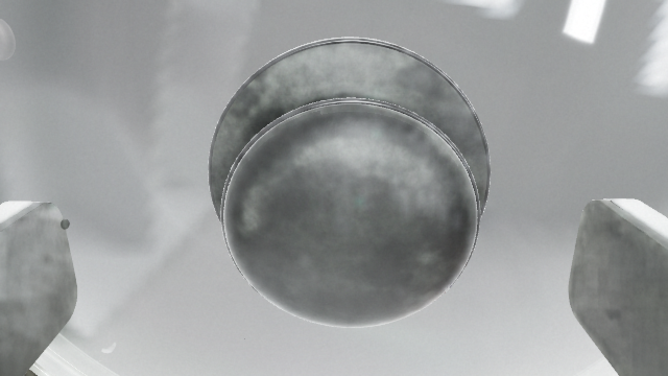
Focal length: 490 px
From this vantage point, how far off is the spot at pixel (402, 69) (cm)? Around 9 centimetres.
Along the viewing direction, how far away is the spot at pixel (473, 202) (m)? Roughly 0.09 metres.
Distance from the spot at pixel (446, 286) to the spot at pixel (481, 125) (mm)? Approximately 33 millimetres.
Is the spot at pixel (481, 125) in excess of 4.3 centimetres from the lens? Yes
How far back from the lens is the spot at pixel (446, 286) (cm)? Depth: 9 centimetres.
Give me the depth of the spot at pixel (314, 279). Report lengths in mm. The depth is 86 millimetres.
